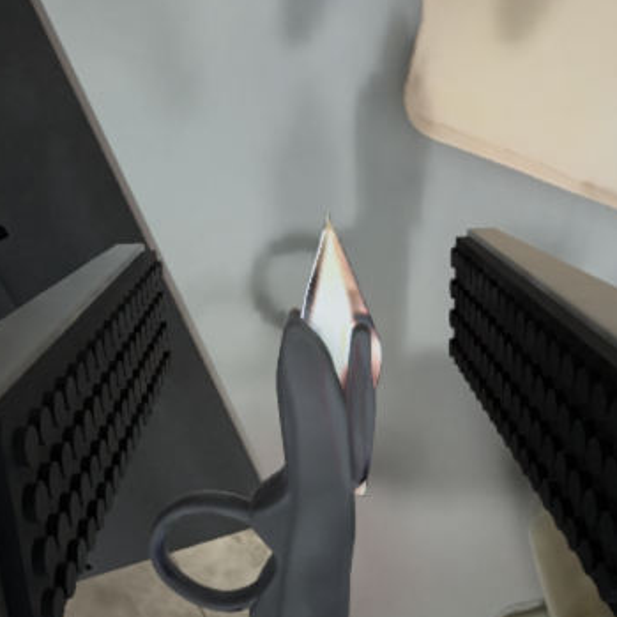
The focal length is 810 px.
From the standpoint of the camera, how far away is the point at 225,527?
824 millimetres

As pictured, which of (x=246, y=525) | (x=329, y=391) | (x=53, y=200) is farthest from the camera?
(x=246, y=525)

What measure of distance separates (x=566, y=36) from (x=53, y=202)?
54.1 centimetres

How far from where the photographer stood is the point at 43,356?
0.242 ft

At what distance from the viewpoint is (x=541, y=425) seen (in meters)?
0.082

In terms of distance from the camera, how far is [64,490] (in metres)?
0.072

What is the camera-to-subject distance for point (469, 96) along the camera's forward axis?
8.78 inches

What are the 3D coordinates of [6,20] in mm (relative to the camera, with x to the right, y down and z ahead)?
(-224, -212, 626)

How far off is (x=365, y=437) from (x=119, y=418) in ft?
0.259

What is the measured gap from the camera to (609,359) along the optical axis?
0.217ft

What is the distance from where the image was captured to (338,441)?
0.160 m

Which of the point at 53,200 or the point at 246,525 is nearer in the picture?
the point at 53,200

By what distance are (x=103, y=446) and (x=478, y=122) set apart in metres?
0.171

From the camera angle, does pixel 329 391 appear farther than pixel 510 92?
No

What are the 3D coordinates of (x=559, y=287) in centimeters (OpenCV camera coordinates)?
(2.7, -0.2, 8.8)

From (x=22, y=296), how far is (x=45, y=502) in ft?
2.267

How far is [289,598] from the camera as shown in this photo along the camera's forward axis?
0.572ft
